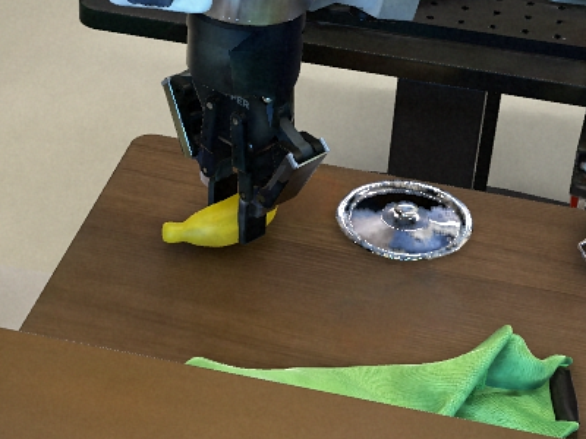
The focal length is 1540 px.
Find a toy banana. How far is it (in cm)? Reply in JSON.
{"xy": [205, 231], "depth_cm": 105.7}
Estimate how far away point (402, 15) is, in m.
1.002
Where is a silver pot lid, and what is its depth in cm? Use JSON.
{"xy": [377, 223], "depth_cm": 110.6}
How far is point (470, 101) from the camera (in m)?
1.290
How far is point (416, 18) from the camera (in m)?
1.224
